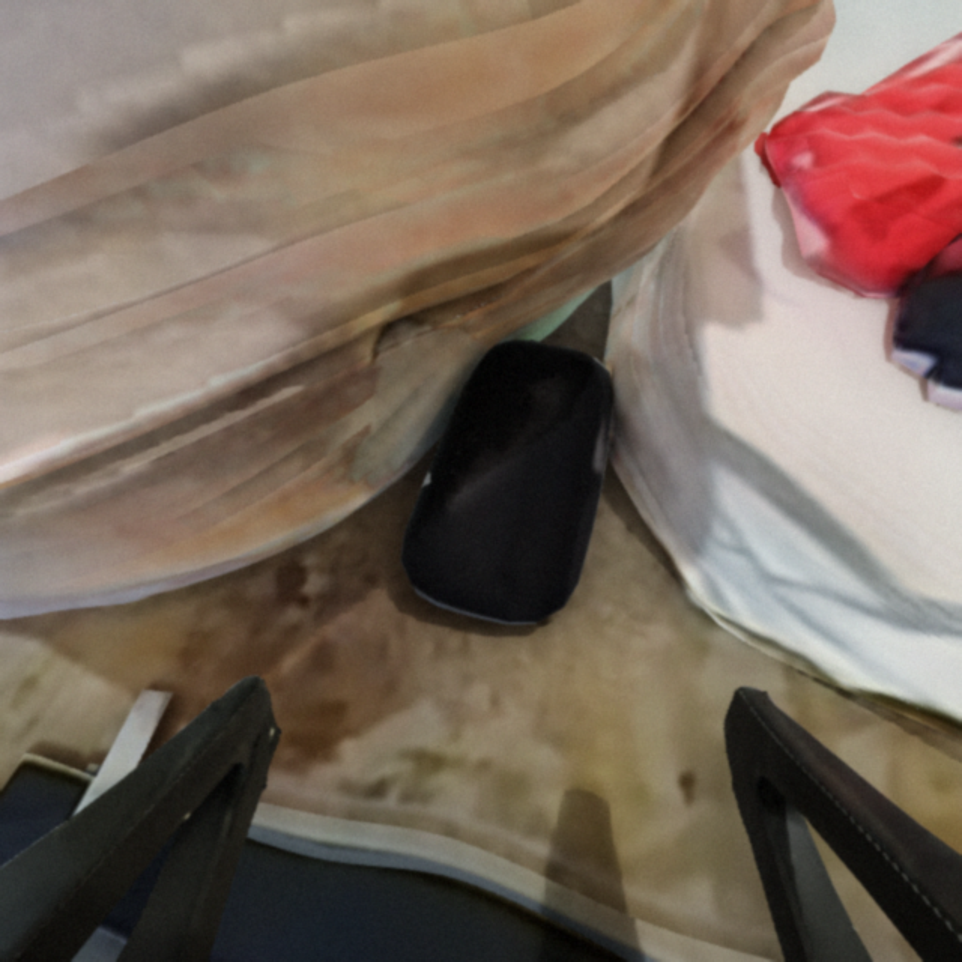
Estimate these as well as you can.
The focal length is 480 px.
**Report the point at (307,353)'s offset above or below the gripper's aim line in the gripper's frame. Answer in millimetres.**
up 66 millimeters

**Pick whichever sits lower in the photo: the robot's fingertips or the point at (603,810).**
the point at (603,810)

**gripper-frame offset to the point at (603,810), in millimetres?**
right 29 millimeters; down 51 millimeters; forward 6 millimeters

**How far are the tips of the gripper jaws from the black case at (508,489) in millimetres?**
about 76 millimeters

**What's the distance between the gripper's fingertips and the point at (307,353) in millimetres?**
about 74 millimeters

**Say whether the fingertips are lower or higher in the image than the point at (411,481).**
lower

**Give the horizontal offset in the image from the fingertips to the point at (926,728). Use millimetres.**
right 116 millimeters

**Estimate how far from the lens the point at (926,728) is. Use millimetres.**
about 128 millimeters

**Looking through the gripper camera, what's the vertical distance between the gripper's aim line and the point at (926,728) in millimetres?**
down 35 millimeters

